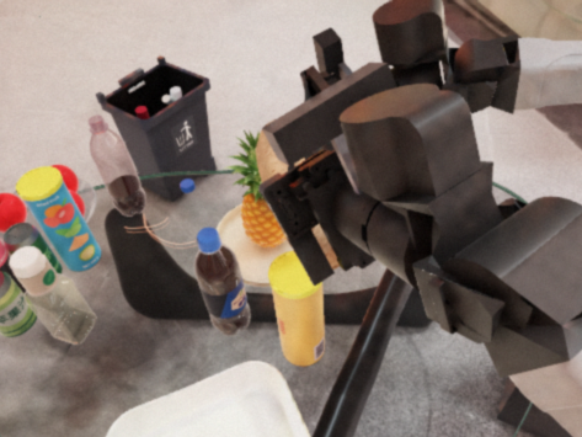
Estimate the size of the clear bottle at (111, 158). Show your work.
Real span ≈ 20.8 cm
Endpoints: (93, 115), (135, 213)
Apparent span = √((135 - 93)² + (213 - 115)²) = 107 px
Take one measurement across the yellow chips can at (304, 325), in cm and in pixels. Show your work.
Real span ≈ 6.5 cm
Endpoints: (278, 329), (323, 323)
Apparent span = √((323 - 278)² + (329 - 323)²) = 45 px
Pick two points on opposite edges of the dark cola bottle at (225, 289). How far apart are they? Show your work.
Real span ≈ 6.1 cm
Endpoints: (203, 297), (243, 283)
Apparent span = √((243 - 203)² + (297 - 283)²) = 42 px
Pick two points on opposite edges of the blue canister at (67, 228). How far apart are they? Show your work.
Real span ≈ 6.6 cm
Endpoints: (49, 238), (84, 219)
Apparent span = √((84 - 49)² + (238 - 219)²) = 40 px
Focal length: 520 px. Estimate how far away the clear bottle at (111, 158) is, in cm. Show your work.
Distance = focal length × real span / apparent span = 520 × 20.8 / 107 = 101.1 cm
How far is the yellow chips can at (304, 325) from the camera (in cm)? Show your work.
Distance = focal length × real span / apparent span = 520 × 6.5 / 45 = 75.1 cm
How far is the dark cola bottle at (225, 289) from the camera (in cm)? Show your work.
Distance = focal length × real span / apparent span = 520 × 6.1 / 42 = 75.5 cm
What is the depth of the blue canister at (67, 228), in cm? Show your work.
Distance = focal length × real span / apparent span = 520 × 6.6 / 40 = 85.8 cm
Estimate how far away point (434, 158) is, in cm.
26.4
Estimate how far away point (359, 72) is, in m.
0.353
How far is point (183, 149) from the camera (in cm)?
151.7
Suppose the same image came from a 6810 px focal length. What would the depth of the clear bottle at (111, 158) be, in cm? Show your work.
Distance = focal length × real span / apparent span = 6810 × 20.8 / 107 = 1323.8 cm
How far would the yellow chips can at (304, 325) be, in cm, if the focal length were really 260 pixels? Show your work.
Distance = focal length × real span / apparent span = 260 × 6.5 / 45 = 37.6 cm
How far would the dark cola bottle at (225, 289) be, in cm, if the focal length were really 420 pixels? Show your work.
Distance = focal length × real span / apparent span = 420 × 6.1 / 42 = 61.0 cm
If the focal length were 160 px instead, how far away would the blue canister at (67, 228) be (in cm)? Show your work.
Distance = focal length × real span / apparent span = 160 × 6.6 / 40 = 26.4 cm
